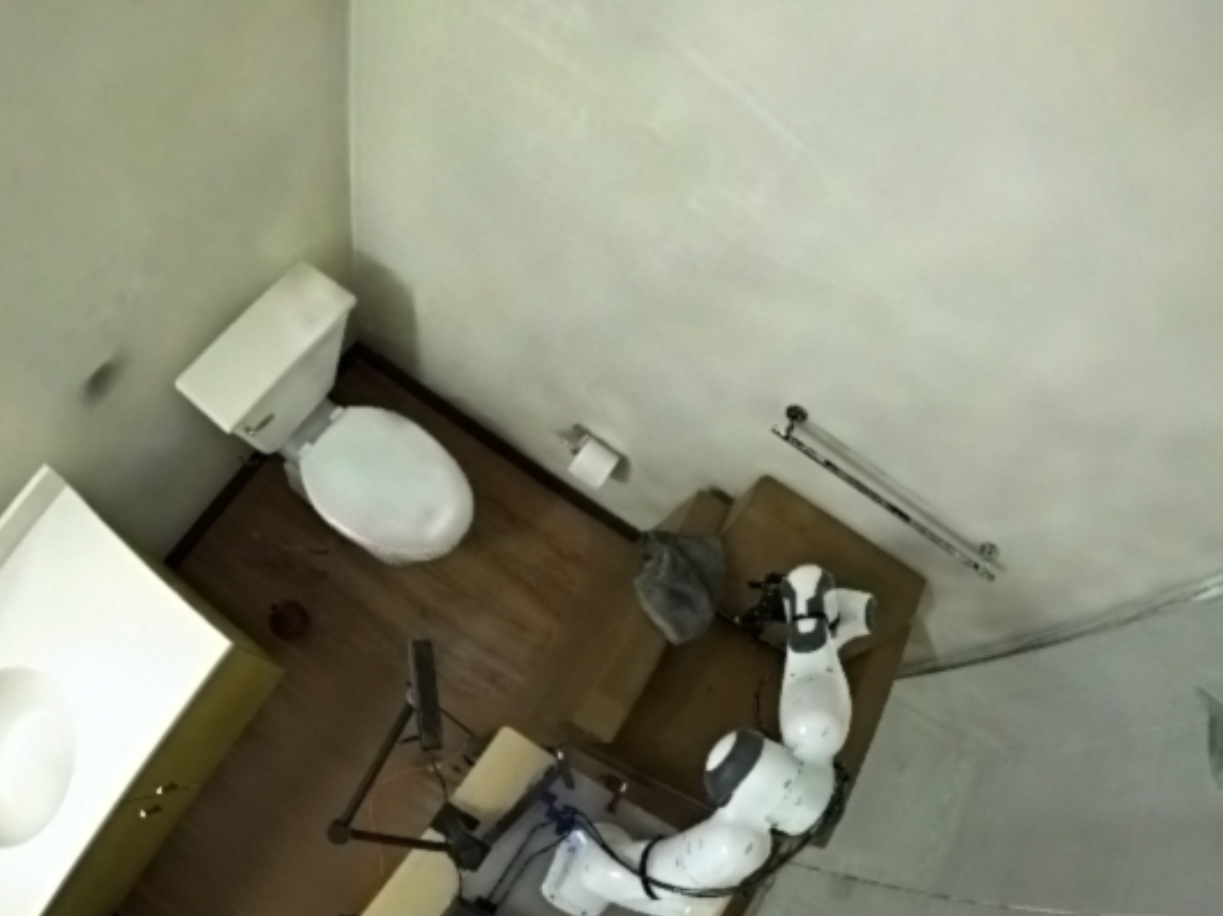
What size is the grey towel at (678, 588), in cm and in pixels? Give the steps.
Physical size ≈ 26.9 cm
Edge pixels: (673, 643), (683, 535)
Size in the image = √((683 - 673)² + (643 - 535)²) = 108 px
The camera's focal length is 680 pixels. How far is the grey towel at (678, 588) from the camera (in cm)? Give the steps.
Distance from the camera = focal length × physical size / size in the image = 680 × 26.9 / 108 = 169.4 cm
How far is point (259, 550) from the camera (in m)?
2.040
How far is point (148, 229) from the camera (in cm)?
108.9
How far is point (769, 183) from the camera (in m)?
1.076
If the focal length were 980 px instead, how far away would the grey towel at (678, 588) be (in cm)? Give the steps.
Distance from the camera = focal length × physical size / size in the image = 980 × 26.9 / 108 = 244.1 cm
